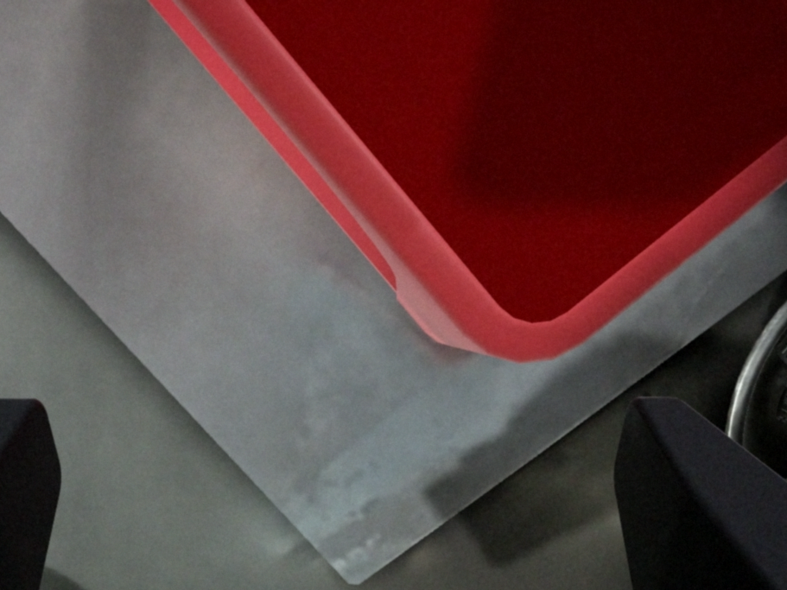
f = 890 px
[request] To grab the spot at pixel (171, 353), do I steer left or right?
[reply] left
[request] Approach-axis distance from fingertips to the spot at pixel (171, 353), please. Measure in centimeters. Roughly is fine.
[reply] 32 centimeters
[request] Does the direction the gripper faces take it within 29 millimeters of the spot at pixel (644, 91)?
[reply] no
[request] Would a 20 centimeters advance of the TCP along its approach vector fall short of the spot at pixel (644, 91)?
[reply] no
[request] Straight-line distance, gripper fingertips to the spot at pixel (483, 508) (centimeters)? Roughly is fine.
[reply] 44 centimeters
